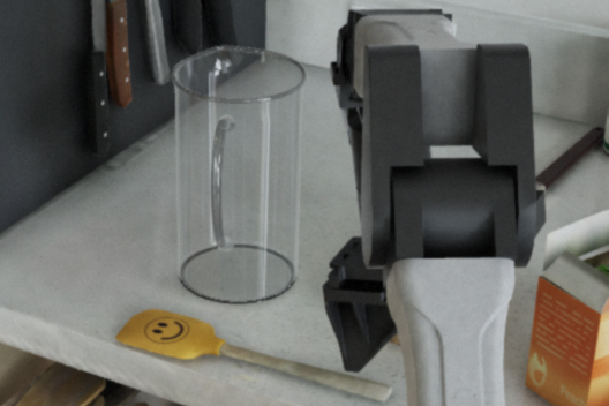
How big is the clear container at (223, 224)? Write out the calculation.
Real size ≈ 22.6 cm
Opposite edges: (239, 47), (239, 304)
Apparent size = 304 - 47 = 257 px
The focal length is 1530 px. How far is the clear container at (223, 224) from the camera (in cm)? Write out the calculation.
Depth = focal length * real size / apparent size = 1530 * 22.6 / 257 = 134.5 cm
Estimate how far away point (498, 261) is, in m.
0.833
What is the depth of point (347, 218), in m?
1.488
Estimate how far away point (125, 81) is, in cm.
155.6
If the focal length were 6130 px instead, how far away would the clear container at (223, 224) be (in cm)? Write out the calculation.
Depth = focal length * real size / apparent size = 6130 * 22.6 / 257 = 539.1 cm
